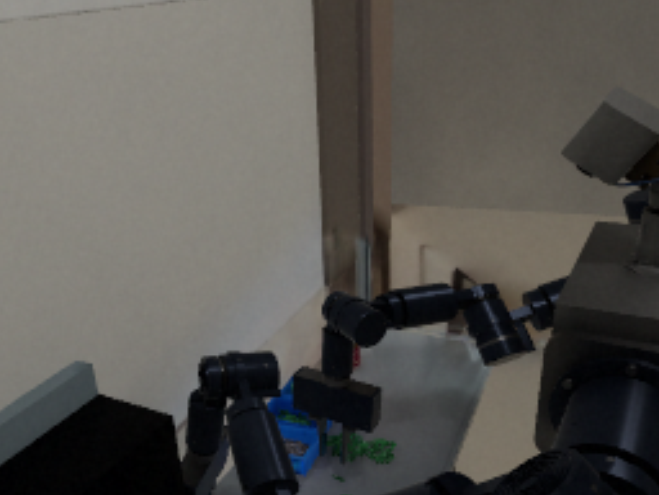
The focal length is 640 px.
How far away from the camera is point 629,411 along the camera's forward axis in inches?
26.68

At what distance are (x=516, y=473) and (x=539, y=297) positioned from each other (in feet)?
2.159

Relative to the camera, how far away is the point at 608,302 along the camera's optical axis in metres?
0.786

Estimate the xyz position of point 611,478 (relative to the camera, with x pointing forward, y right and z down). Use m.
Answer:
(0.601, 0.231, 0.200)

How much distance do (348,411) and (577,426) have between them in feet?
1.887

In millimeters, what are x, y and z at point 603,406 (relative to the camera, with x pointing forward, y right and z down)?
(689, 256, 158)

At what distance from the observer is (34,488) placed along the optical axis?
0.678 metres

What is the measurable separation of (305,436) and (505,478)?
31.76 inches

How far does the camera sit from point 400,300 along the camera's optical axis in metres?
1.177

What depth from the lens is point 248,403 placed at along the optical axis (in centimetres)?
86.7

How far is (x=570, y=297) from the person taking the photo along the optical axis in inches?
31.53

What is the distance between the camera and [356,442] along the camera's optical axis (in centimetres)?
138.6

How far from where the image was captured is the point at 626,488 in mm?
598

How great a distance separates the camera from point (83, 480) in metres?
0.693

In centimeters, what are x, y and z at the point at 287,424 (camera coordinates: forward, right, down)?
(138.9, -10.0, 38.7)
